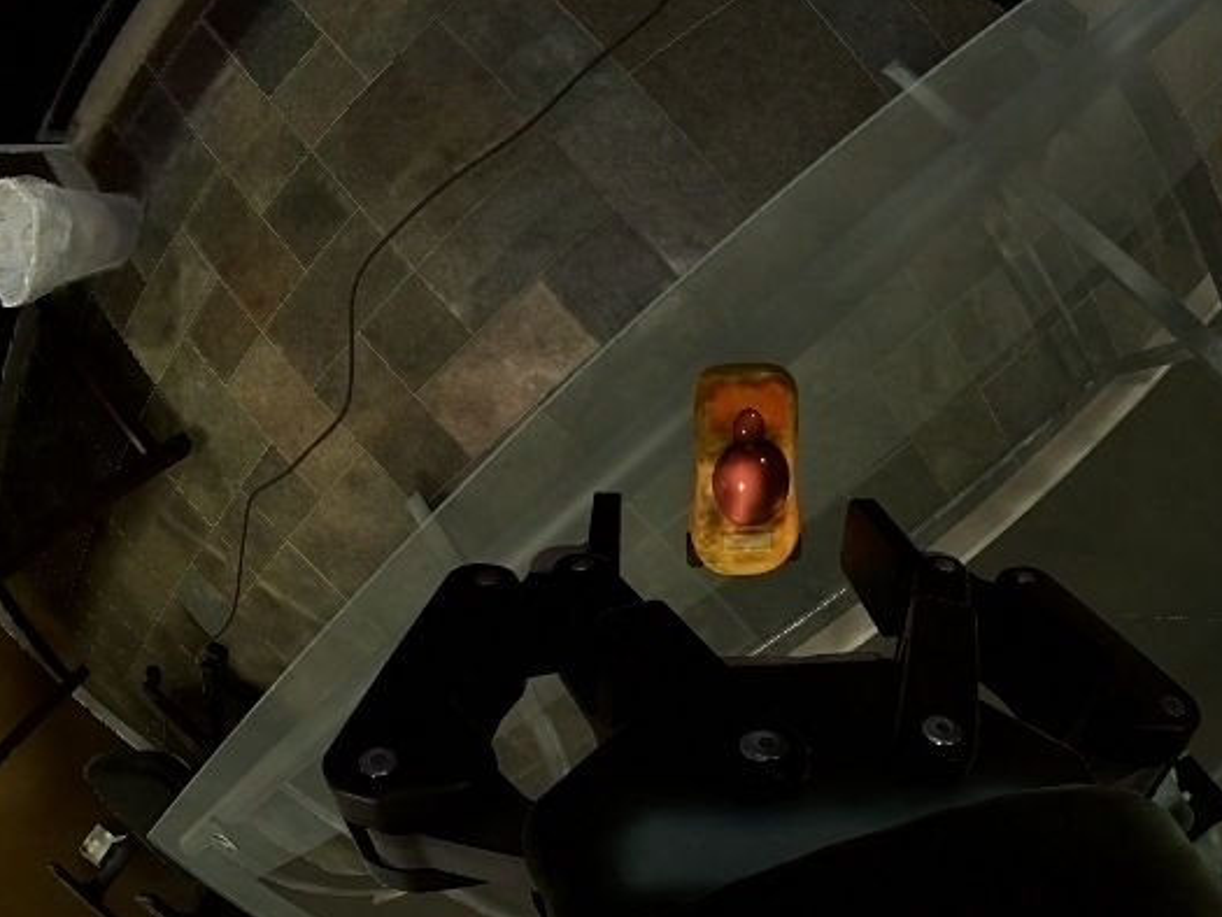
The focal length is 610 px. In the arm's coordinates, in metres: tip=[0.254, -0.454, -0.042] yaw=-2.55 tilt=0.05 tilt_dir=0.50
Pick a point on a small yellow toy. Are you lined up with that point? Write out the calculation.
Small yellow toy: at (748, 506)
Where the gripper would land: (724, 479)
Gap right in the picture ≈ 0.008 m
Gap up in the picture ≈ -0.008 m
Picture right, in the arm's axes = (cos(yaw), sin(yaw)) = (cos(-2.55), sin(-2.55)) = (-0.830, -0.558)
Picture up, in the arm's axes = (-sin(yaw), cos(yaw)) = (0.558, -0.830)
Move = gap right × picture right + gap up × picture up = 0.008 × (-0.830, -0.558) + (-0.008) × (0.558, -0.830) = (-0.011, 0.002) m
New position = tip + move = (0.254, -0.454) + (-0.011, 0.002) = (0.243, -0.452) m
Distance to move = √((-0.011)² + 0.002²) = 0.011 m
Lined up (within 0.02 m)? 0.011 < 0.02, so yes
